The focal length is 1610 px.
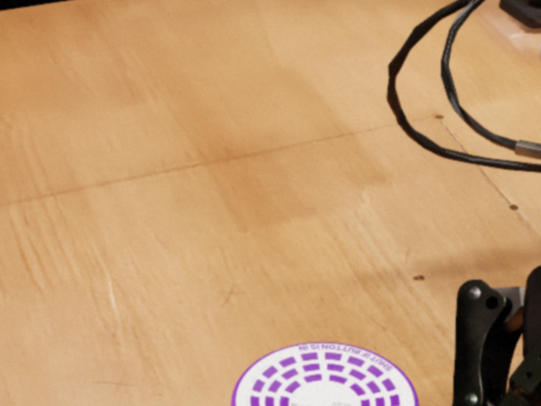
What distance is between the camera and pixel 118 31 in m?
1.068

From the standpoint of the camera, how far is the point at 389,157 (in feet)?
3.099

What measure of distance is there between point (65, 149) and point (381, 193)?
0.619 ft

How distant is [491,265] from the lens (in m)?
0.859

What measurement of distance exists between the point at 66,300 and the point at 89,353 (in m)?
0.045

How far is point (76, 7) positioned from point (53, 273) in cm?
29.9

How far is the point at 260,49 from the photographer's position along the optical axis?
3.442ft

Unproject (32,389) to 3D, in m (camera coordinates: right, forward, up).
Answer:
(-0.115, 0.772, -0.090)

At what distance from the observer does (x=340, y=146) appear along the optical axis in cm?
95.4

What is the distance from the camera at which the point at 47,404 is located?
76.4cm

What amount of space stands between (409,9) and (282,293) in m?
0.327

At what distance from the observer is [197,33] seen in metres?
1.066

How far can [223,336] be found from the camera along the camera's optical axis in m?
0.807

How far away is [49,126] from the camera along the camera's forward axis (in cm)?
96.9

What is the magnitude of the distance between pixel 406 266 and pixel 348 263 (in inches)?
1.21

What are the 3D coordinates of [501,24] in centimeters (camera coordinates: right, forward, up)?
(15.4, 108.0, 11.9)

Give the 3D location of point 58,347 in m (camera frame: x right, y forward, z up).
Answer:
(-0.106, 0.799, -0.072)
